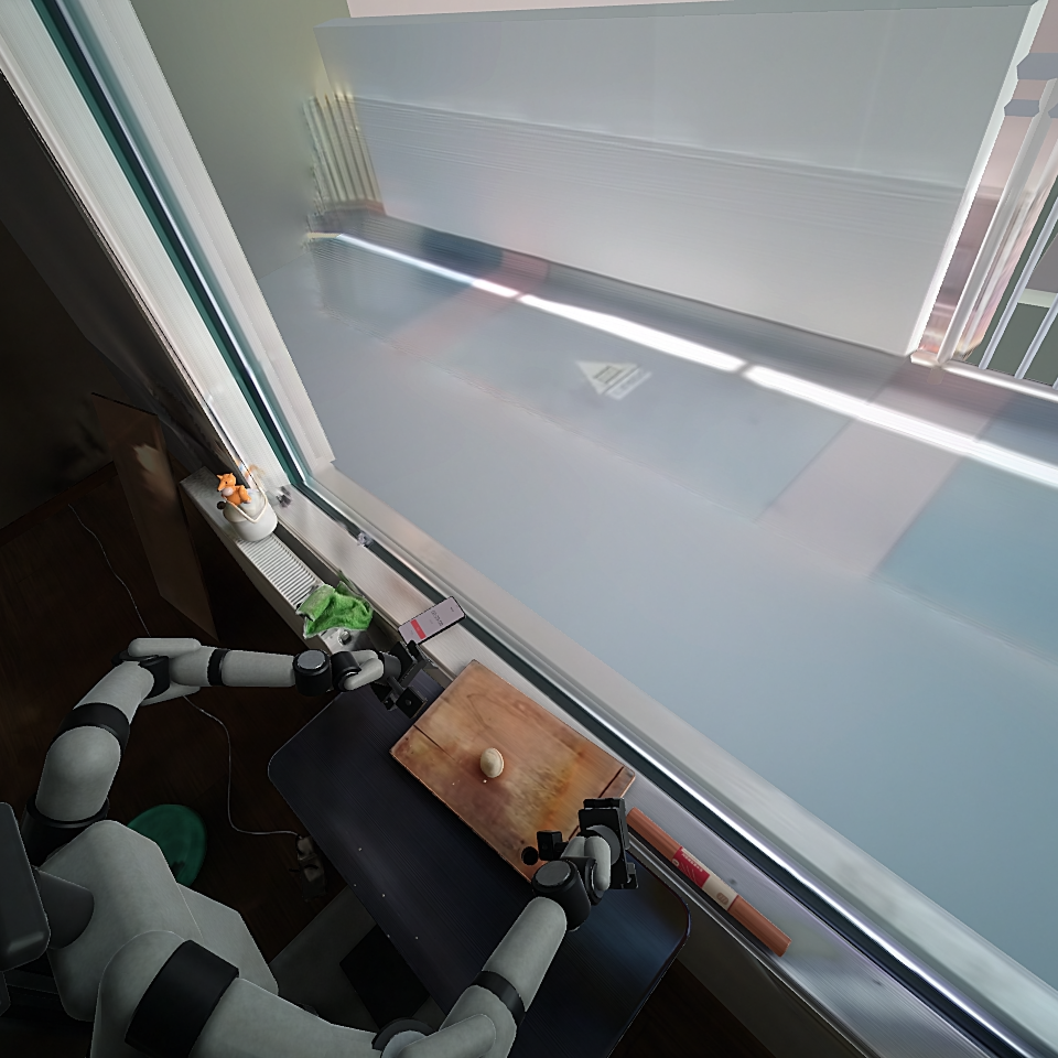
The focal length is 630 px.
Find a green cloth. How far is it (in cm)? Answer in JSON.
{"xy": [346, 612], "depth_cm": 153.8}
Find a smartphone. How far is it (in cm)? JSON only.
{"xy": [428, 629], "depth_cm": 145.6}
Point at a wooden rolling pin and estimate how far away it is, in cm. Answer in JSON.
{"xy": [757, 919], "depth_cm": 95.2}
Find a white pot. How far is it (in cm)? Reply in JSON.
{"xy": [244, 520], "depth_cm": 171.6}
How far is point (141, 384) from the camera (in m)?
2.460
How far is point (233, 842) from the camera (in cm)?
192.6
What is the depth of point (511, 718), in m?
1.254
